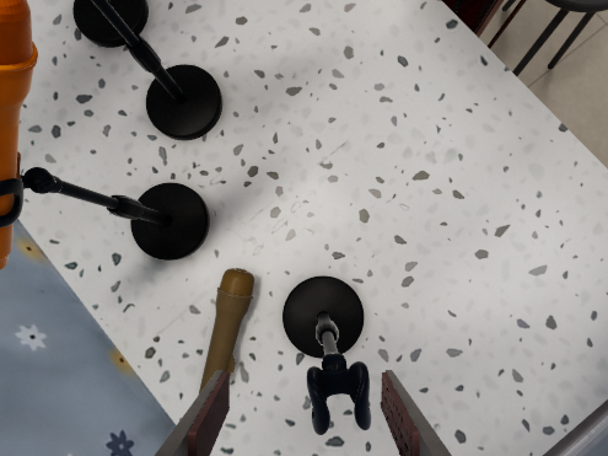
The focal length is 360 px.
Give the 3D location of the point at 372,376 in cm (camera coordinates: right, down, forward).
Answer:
(9.6, 20.8, 49.0)

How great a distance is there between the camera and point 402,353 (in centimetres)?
49.1

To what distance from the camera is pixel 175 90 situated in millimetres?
497

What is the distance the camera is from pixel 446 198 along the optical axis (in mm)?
514

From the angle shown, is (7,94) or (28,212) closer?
(7,94)

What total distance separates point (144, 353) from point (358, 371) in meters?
0.406

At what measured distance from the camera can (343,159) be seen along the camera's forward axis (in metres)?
0.529

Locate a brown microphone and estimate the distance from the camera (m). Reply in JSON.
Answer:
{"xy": [235, 293], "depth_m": 0.465}

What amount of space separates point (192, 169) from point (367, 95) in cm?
28.4

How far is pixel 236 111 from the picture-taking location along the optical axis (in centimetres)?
54.7

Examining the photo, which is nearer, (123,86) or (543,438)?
(543,438)

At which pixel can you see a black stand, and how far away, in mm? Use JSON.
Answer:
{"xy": [334, 307], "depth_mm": 484}

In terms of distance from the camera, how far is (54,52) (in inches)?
22.60

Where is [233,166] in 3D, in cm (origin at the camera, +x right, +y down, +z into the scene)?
(-10.4, -9.0, 53.7)

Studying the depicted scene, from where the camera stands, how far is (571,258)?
49.5 centimetres

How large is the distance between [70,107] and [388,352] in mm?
601

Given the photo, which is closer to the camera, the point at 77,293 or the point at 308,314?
the point at 308,314

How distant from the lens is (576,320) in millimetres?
485

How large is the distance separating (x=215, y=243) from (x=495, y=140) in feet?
1.422
